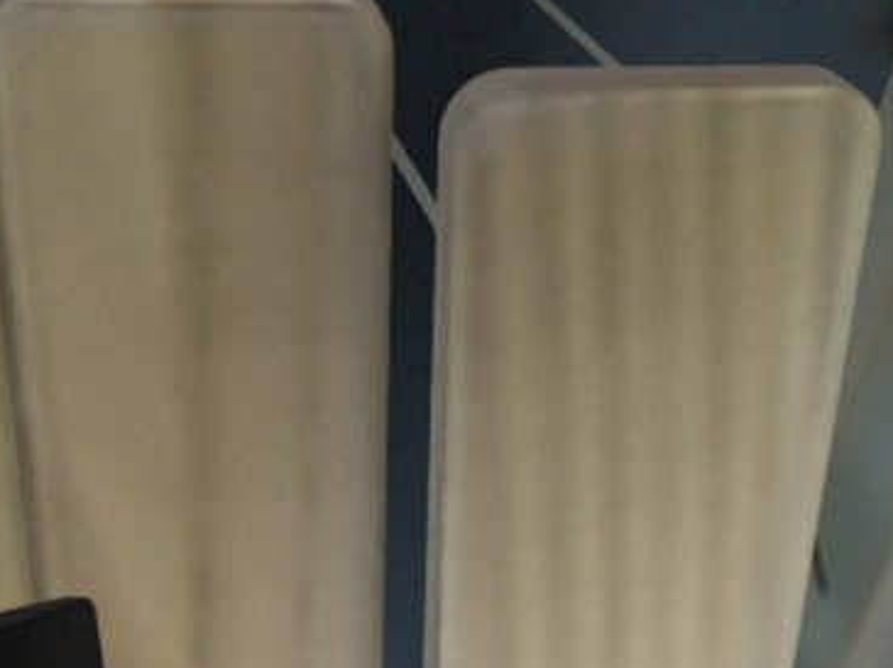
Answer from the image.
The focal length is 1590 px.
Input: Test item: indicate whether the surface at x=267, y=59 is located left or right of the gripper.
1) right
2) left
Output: 2
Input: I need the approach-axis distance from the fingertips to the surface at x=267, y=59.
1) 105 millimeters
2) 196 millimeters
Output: 1
